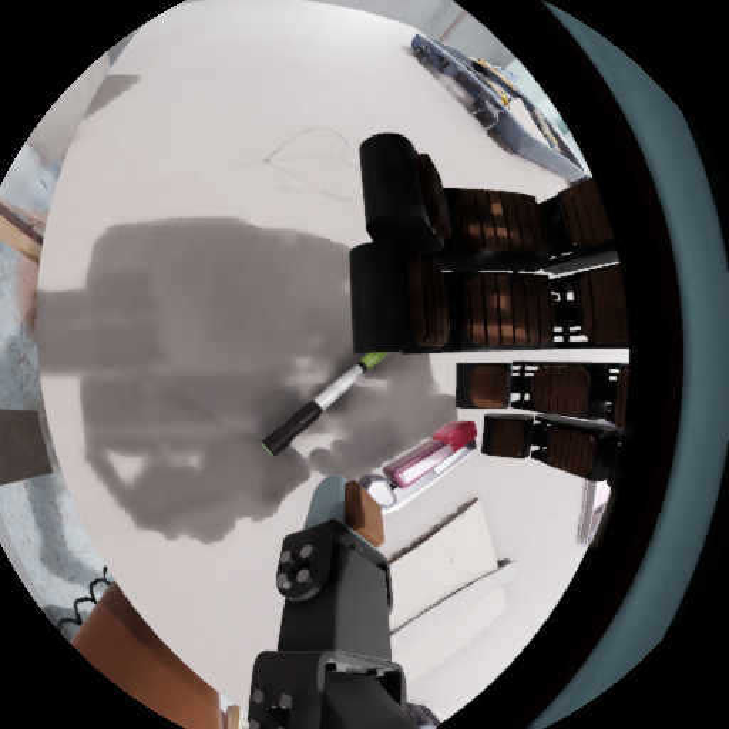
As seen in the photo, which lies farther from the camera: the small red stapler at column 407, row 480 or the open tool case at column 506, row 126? the open tool case
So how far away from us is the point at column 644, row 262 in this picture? 2.4 centimeters
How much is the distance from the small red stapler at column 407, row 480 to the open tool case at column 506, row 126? 42.5 centimeters
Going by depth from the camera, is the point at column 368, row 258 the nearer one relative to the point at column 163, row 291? yes
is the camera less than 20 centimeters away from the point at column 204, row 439 yes
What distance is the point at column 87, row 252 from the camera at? 9.0 centimeters
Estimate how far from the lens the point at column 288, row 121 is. 15.0 centimeters
